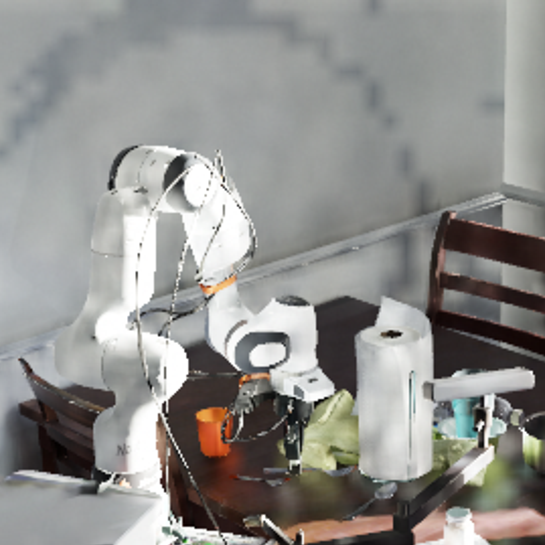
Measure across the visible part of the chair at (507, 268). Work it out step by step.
True size: about 27.1 cm
Opposite edges: (491, 337), (516, 231)
Apparent size = sqrt((516 - 491)^2 + (337 - 231)^2) = 109 px
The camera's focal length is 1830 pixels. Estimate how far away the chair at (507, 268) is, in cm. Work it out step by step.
Distance from the camera = focal length * true size / apparent size = 1830 * 27.1 / 109 = 455.0 cm
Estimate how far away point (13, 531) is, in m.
2.931
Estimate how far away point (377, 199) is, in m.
4.607
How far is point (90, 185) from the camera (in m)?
4.058
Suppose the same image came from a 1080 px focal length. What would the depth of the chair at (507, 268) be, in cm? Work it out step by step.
Distance from the camera = focal length * true size / apparent size = 1080 * 27.1 / 109 = 268.5 cm
